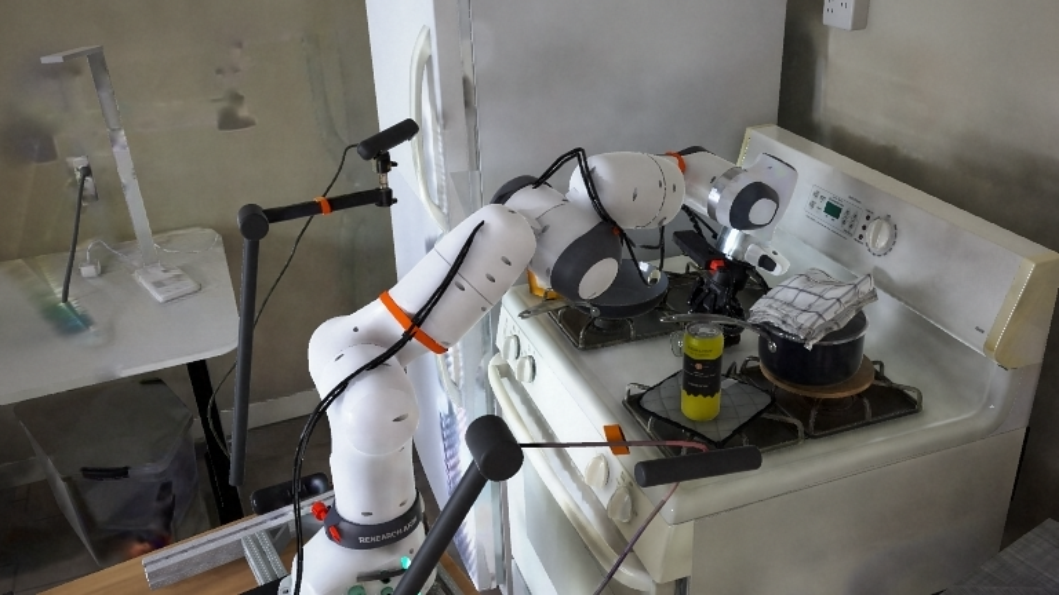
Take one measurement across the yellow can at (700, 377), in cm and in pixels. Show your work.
Actual span ~ 15.2 cm
Edge pixels: (698, 421), (704, 321)
Apparent span = sqrt((704 - 698)**2 + (421 - 321)**2) = 100 px
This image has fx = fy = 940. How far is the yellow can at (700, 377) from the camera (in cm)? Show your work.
Depth = focal length * actual span / apparent span = 940 * 15.2 / 100 = 142.9 cm
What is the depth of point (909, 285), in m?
1.538
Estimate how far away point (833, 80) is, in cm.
201.2
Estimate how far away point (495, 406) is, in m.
2.091
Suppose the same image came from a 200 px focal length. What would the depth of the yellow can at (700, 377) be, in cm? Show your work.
Depth = focal length * actual span / apparent span = 200 * 15.2 / 100 = 30.4 cm
